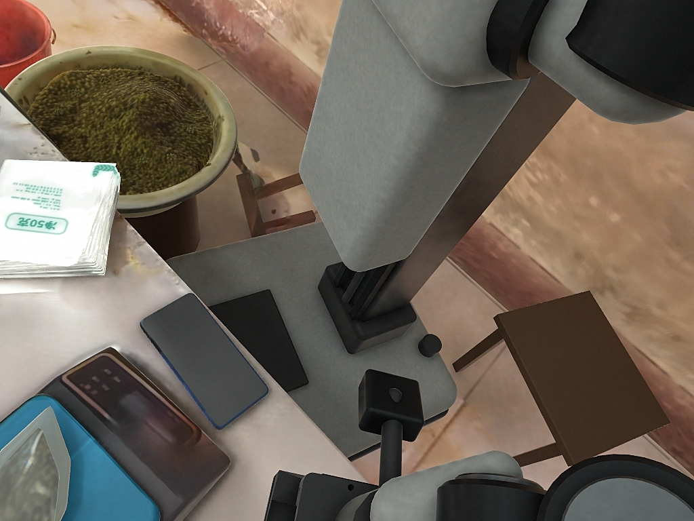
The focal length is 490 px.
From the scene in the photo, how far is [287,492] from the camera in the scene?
12.51 inches

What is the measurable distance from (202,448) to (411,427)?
0.298m

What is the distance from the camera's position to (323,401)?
86.9cm

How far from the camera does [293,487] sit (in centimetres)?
31.9

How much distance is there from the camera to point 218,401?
1.888 feet

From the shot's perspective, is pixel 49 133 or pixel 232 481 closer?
pixel 232 481

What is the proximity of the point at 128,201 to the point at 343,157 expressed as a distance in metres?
0.453

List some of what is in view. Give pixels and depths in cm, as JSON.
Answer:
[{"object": "wooden stool", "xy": [541, 337], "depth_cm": 98.9}, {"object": "basin", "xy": [208, 100], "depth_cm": 96.1}, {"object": "white bag", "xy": [43, 207], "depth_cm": 60.8}, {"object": "dark phone", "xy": [194, 329], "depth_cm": 61.3}]

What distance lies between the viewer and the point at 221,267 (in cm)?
95.1

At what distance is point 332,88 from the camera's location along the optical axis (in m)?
0.476

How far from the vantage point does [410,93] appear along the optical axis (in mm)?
371

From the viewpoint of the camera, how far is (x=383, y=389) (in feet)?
1.123

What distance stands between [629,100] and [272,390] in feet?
1.619

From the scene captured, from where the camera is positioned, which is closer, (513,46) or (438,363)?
(513,46)

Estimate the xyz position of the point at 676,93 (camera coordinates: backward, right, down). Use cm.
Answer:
(-23.3, 15.7, -7.9)

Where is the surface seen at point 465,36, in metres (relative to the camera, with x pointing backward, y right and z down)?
(-0.282, 0.068, -0.129)

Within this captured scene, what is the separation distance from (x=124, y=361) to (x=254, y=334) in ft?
1.127

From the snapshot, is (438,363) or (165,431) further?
(438,363)
